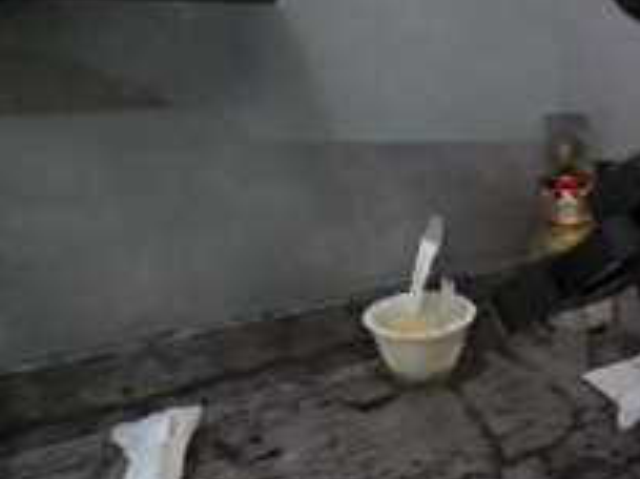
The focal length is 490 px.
The estimated depth of the surface at (383,304) from the camera is 52.3 centimeters.
Between the surface at (603,247) and the surface at (118,420), the one lying at greater depth is the surface at (118,420).
The camera depth at the white cup located at (417,363) is 45.6 centimeters.
Of the surface at (587,404) and the surface at (14,382), the camera is closer to the surface at (587,404).
The surface at (509,417) sits 41.2 centimeters from the camera.
